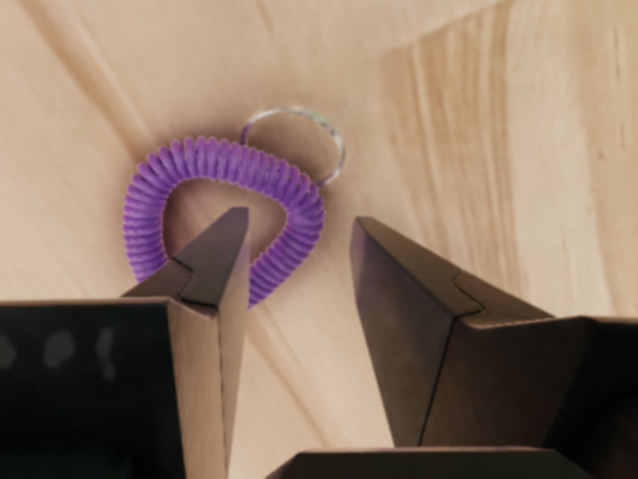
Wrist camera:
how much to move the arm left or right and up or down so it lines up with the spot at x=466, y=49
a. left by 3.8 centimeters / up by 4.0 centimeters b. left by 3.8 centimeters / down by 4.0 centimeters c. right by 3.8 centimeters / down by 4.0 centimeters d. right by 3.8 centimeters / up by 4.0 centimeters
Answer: d
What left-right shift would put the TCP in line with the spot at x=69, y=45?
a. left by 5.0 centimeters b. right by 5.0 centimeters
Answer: a
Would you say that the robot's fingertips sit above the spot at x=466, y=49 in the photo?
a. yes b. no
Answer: b
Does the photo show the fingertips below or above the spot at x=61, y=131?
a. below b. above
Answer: a
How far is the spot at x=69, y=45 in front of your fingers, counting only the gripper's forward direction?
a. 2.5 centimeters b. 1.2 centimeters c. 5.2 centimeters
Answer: b
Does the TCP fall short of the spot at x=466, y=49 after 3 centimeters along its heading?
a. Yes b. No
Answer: b
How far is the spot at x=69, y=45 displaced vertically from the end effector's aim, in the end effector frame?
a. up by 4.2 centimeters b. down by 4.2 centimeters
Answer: a
